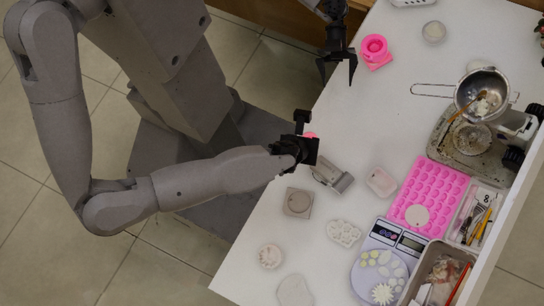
What distance separates the clear tool tray seen at (461, 212) from the camera? Answer in a sentence.
The estimated depth of the clear tool tray seen at (461, 212) from the camera is 6 ft.
Checking: how far is the metal pot seen at (467, 88) from the lavender kitchen scale seen at (365, 280)? Answer in a sentence.
The direct distance between the metal pot seen at (467, 88) and the lavender kitchen scale seen at (365, 280) works out to 2 ft.
Judge whether the off-white round disc seen at (416, 216) lies more than 4 ft away from the camera.
yes
Give me the range from the camera to the translucent square mold seen at (375, 178). Answer in a sentence.
By my estimate, the translucent square mold seen at (375, 178) is 6 ft from the camera.
Need depth of pixel (437, 292) from the camera. Answer in a sentence.
Looking through the camera, pixel (437, 292) is about 6 ft away.
